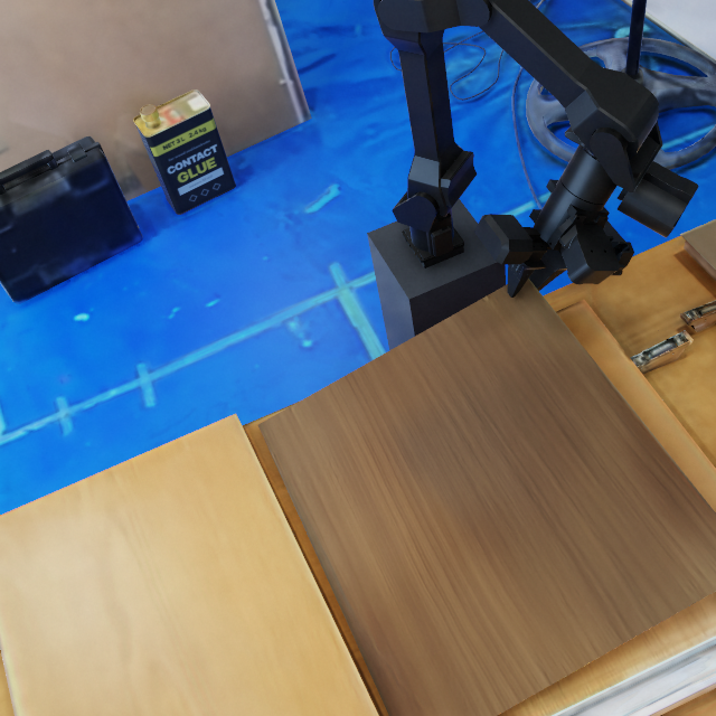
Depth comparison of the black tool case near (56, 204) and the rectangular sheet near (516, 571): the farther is the black tool case.
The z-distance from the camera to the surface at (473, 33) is 2550 millimetres.
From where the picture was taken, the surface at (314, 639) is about 932 millimetres away.
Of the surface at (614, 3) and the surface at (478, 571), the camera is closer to the surface at (478, 571).
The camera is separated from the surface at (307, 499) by 1039 millimetres.
